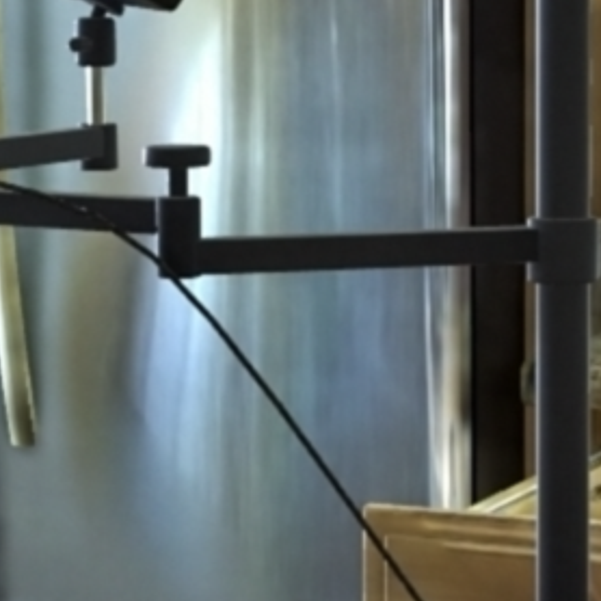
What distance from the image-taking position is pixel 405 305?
2485 mm

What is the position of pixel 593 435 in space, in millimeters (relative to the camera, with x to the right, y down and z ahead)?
(264, 122, 2642)

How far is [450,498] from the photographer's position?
2501 mm

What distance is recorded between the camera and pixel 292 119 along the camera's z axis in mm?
2504

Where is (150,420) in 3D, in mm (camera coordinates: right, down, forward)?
(-133, 106, 2594)

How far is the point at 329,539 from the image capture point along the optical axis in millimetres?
2538

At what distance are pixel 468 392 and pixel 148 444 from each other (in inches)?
11.50

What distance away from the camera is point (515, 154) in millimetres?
2608

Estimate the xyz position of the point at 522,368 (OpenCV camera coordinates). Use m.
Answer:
(0.195, 0.060, 2.586)

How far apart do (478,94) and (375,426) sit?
29.8 cm

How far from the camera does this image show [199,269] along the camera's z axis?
5.730 ft

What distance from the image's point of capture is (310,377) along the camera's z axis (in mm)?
2527

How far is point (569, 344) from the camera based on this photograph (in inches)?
70.76

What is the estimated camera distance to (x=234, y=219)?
2537 millimetres
